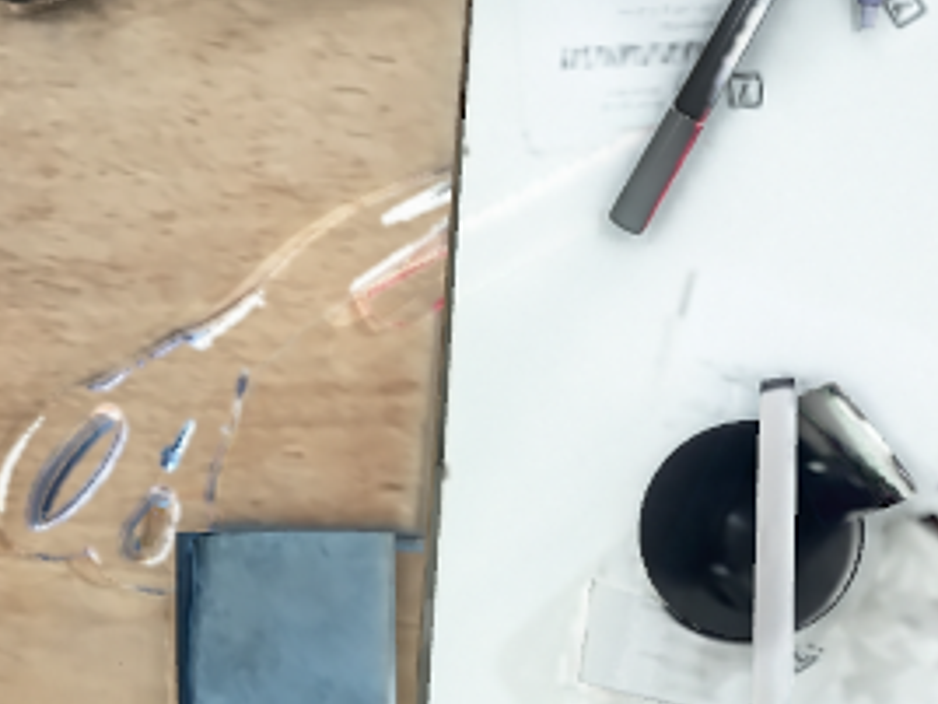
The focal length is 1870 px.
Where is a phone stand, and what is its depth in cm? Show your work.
Position in the image: (743, 551)
Edges: (640, 511), (839, 602)
Apparent span = √((839 - 640)² + (602 - 511)²) = 219 px
Actual span ≈ 8.5 cm
Distance from the camera = focal length · actual span / apparent span = 1870 · 8.5 / 219 = 72.6 cm
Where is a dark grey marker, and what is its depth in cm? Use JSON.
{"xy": [708, 89], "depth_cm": 69.6}
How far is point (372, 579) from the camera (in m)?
0.730
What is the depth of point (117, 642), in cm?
74.9
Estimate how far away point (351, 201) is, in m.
0.725
